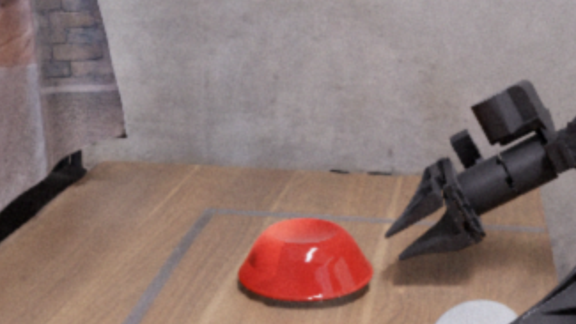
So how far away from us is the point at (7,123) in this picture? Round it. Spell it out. one hundred twenty-three centimetres
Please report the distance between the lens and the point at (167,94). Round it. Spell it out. one hundred sixty-four centimetres
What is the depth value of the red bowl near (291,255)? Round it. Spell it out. one hundred eleven centimetres
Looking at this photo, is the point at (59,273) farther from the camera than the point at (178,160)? no
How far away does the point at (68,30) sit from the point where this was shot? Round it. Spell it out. one hundred forty-two centimetres
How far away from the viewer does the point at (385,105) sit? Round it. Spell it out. one hundred fifty-eight centimetres
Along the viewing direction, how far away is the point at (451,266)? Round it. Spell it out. one hundred twenty-three centimetres
